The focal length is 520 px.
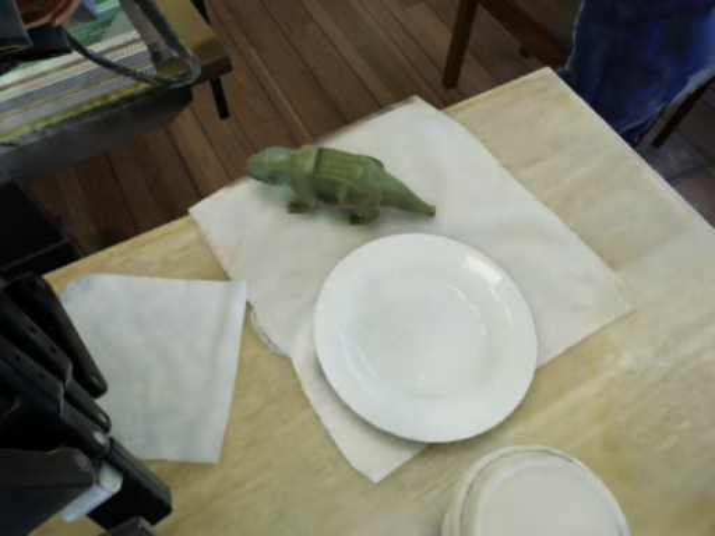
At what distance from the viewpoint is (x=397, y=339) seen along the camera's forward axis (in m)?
0.414

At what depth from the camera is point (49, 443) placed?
0.181m

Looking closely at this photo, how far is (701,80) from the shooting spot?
4.493 feet

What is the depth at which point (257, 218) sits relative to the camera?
1.533 feet

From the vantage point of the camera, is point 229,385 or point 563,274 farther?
point 563,274

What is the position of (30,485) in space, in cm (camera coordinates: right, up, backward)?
(-8.3, -5.5, -13.3)

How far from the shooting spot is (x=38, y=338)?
0.174m

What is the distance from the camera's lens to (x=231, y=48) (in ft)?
6.157

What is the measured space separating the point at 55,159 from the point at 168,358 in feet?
1.126

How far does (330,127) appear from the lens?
1.714 metres

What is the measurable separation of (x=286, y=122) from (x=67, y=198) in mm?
706

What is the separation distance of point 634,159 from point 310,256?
1.109ft

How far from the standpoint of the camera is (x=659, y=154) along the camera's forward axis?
1.708 m

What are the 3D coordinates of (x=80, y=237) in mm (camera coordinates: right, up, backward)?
(-790, 86, -1489)

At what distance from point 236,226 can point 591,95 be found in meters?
0.858

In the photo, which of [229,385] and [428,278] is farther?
[428,278]

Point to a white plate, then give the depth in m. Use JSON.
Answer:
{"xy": [407, 324], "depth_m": 0.421}
